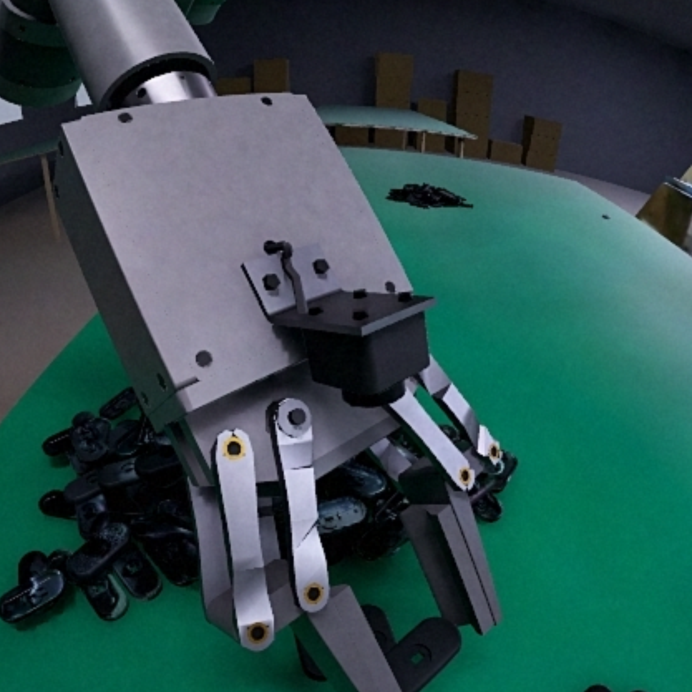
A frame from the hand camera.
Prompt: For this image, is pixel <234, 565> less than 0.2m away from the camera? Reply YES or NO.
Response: YES

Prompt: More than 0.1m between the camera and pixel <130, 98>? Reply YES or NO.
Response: YES

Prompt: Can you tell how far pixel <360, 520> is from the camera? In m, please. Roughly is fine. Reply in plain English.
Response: About 0.26m from the camera.

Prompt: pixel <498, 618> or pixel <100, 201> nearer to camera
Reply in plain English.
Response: Pixel <100, 201>.

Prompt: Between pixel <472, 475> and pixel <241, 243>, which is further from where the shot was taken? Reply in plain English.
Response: That's pixel <472, 475>.

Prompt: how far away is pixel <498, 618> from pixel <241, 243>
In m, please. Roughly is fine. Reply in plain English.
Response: 0.16m or so.

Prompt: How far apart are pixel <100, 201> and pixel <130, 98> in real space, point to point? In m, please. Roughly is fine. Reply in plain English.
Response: approx 0.05m

